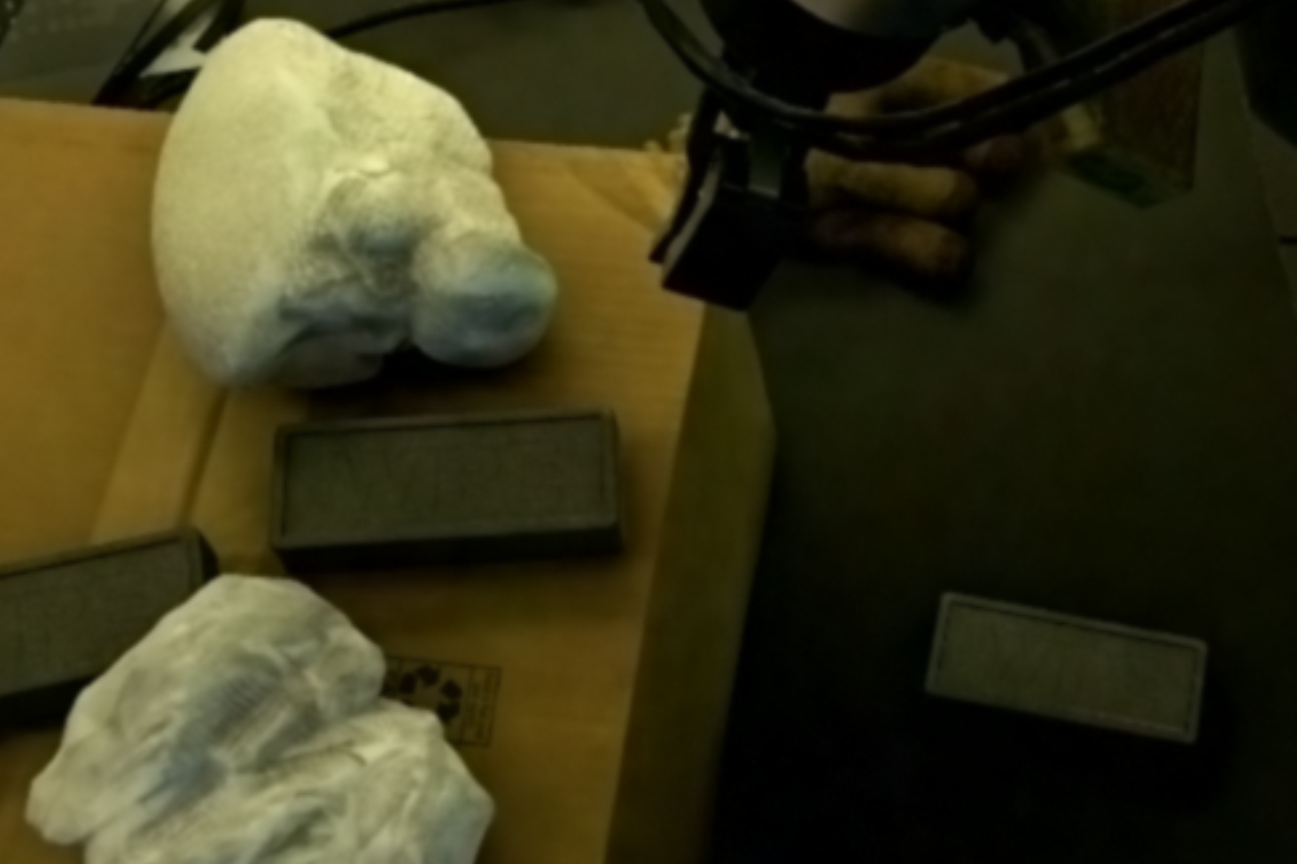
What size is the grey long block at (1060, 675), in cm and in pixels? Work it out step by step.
Physical size ≈ 12.5 cm
Opposite edges: (930, 650), (1200, 702)
Size in pixels = √((1200 − 930)² + (702 − 650)²) = 275 px
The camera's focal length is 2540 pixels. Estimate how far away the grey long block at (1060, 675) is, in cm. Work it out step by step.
Distance = focal length × physical size ÷ size in pixels = 2540 × 12.5 ÷ 275 = 115.5 cm
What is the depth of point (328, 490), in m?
0.928
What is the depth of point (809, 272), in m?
1.301
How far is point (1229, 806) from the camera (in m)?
1.155
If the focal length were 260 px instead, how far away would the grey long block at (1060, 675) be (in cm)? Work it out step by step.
Distance = focal length × physical size ÷ size in pixels = 260 × 12.5 ÷ 275 = 11.8 cm
